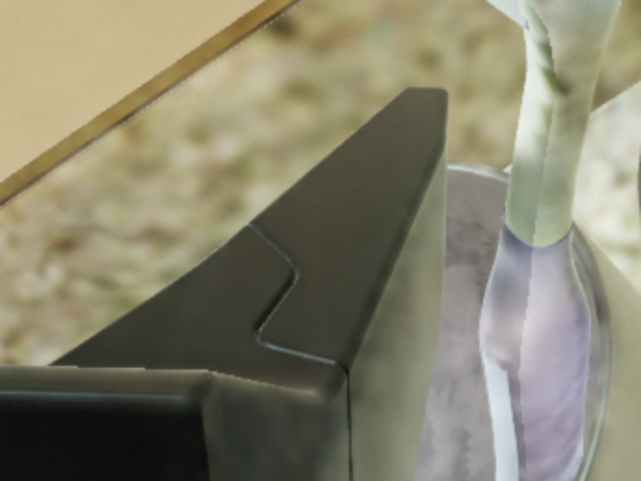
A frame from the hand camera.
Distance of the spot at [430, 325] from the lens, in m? 0.094 m
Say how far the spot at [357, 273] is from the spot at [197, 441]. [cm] 3.4 cm
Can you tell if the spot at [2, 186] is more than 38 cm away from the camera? no
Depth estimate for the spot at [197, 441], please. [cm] 3.7 cm
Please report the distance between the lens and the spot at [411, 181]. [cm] 8.4 cm
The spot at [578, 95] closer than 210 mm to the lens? yes
